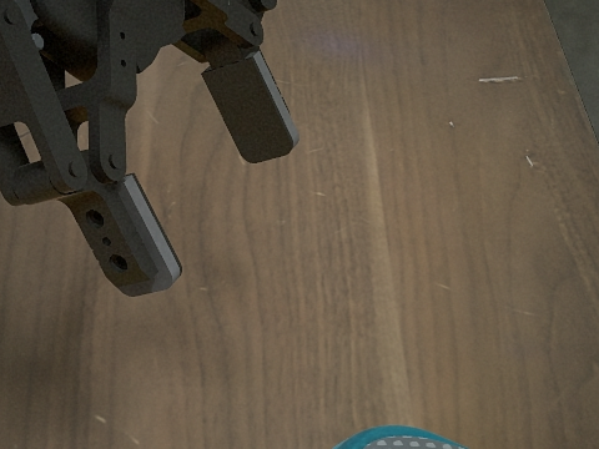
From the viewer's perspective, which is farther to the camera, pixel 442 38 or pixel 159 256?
pixel 442 38

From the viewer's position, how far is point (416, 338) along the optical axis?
672mm

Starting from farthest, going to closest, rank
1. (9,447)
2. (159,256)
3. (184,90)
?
(184,90) → (9,447) → (159,256)

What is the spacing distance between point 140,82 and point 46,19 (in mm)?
355

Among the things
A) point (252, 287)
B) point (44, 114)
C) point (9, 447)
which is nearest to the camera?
point (44, 114)

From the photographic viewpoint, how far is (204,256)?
71.9 cm

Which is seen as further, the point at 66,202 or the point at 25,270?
the point at 25,270

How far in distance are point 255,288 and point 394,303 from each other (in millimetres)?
58

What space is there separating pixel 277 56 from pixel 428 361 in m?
0.273

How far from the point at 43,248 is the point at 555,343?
220mm

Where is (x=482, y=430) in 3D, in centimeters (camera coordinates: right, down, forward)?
(6.8, 7.6, 62.4)

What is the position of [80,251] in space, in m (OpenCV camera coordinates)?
(-0.094, 0.011, 0.719)

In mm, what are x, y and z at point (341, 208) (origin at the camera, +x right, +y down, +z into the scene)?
(19, -7, 755)

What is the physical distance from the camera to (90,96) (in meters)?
0.506

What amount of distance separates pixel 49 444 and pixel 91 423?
0.75 inches

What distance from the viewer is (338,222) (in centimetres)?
74.5

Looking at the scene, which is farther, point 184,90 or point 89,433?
point 184,90

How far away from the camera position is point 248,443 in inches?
24.14

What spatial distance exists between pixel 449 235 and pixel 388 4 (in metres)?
0.243

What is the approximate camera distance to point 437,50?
897mm

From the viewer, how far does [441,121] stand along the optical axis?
0.829 meters

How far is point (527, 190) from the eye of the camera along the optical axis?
775mm

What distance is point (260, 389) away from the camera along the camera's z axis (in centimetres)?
64.1
